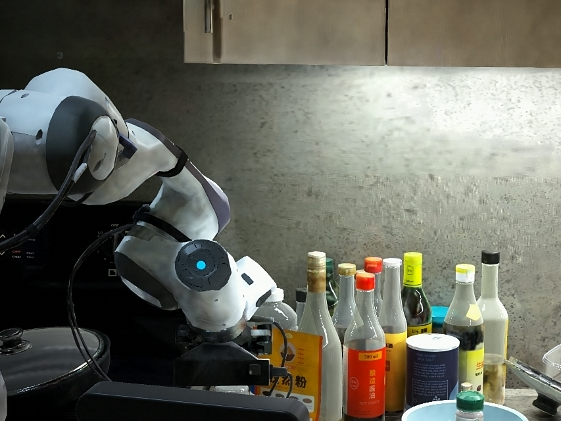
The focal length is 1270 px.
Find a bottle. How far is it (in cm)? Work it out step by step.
Position in the image: (359, 382)
Edges: (343, 354), (385, 355)
Size in the image = √((385 - 343)² + (355 - 354)²) = 42 px
Physical size ≈ 6.7 cm
Distance = focal length × physical size / size in the image = 1270 × 6.7 / 42 = 202.6 cm
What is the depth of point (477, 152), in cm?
218.6
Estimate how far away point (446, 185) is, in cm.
220.0
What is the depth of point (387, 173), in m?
2.203
